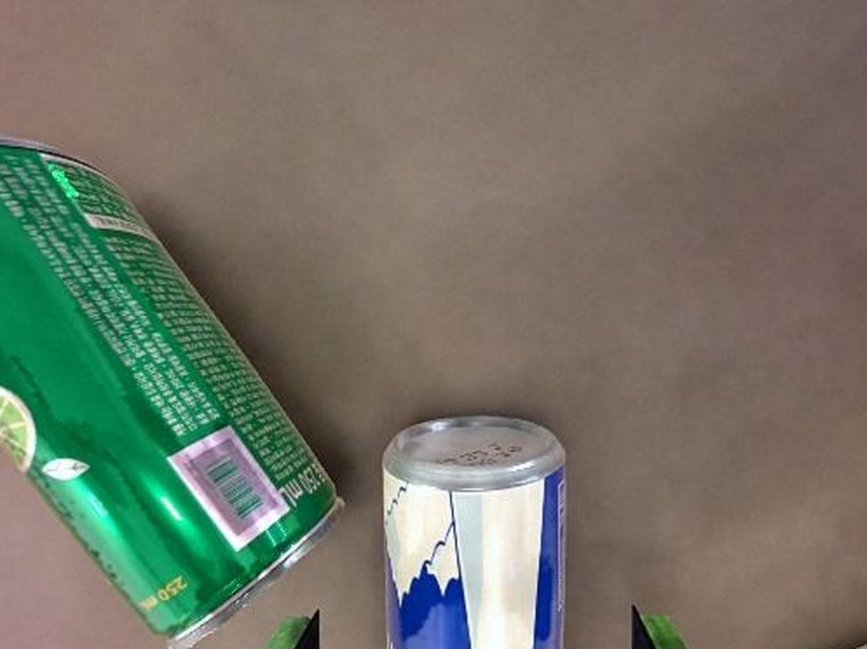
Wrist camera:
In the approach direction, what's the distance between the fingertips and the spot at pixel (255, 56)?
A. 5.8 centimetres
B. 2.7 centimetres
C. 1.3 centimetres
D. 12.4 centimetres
B.
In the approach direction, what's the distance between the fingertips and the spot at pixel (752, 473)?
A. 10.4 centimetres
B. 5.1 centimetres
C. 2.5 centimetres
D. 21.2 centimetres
C.
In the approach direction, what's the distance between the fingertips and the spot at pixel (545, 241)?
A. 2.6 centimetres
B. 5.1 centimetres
A.
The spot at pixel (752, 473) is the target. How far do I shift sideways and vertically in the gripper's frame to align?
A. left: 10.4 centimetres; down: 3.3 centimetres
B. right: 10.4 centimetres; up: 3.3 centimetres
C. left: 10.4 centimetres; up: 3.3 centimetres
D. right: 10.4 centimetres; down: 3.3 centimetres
B.
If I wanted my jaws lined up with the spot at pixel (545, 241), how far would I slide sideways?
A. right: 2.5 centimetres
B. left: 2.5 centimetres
A.
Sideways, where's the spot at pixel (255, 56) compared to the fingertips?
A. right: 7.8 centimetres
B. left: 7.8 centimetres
B.
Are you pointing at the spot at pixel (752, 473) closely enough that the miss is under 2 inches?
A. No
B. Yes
A.
